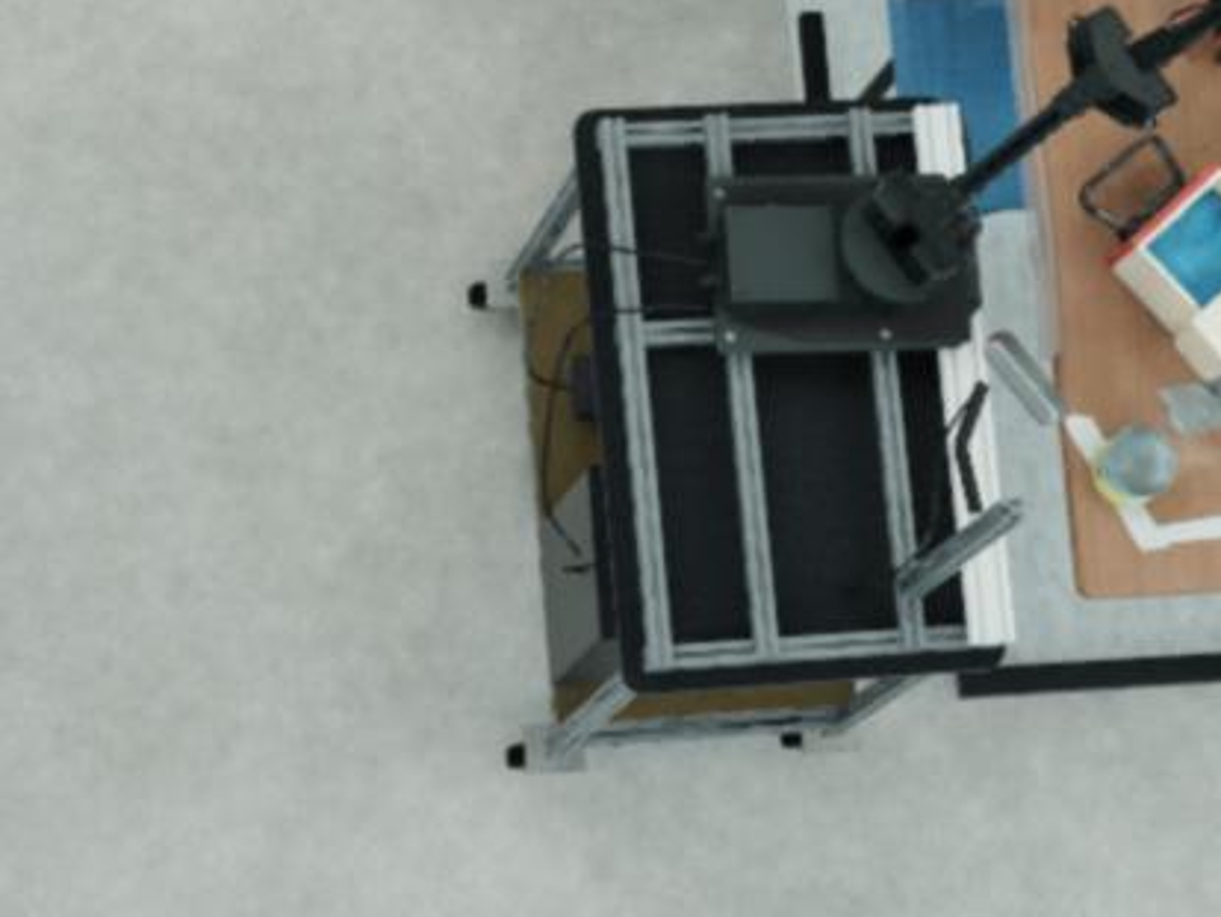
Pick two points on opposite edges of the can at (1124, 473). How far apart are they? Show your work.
Real size ≈ 7.7 cm
Opposite edges: (1100, 493), (1167, 439)
Size in the image = sqrt((1167 - 1100)^2 + (493 - 439)^2) = 86 px
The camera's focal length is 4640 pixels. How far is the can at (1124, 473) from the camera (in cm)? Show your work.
Depth = focal length * real size / size in the image = 4640 * 7.7 / 86 = 415.4 cm
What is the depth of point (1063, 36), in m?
4.236
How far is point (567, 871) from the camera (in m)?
4.604
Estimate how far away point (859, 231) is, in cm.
404.6
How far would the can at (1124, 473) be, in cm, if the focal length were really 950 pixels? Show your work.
Depth = focal length * real size / size in the image = 950 * 7.7 / 86 = 85.1 cm
